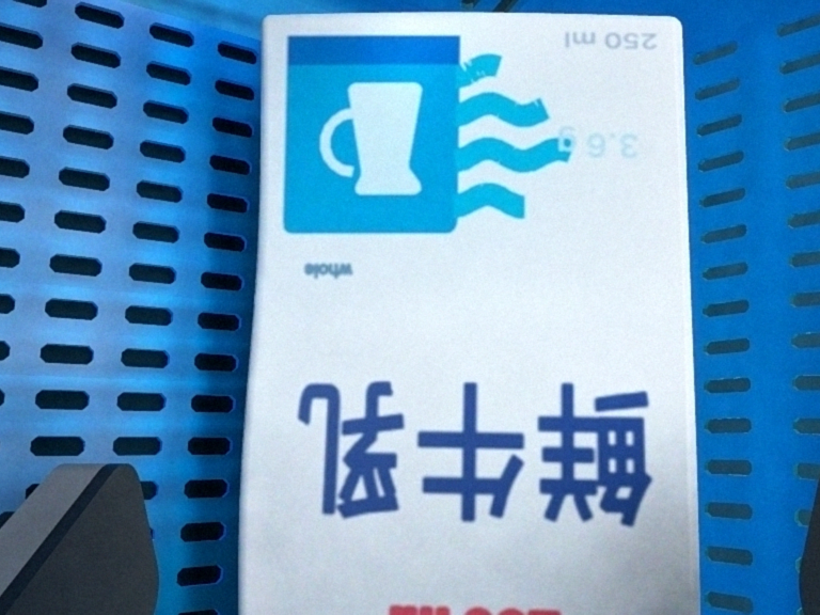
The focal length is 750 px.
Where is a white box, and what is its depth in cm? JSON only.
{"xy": [487, 378], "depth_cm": 10.9}
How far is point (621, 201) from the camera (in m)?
0.11
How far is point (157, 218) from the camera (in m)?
0.13
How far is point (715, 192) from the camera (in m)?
0.14
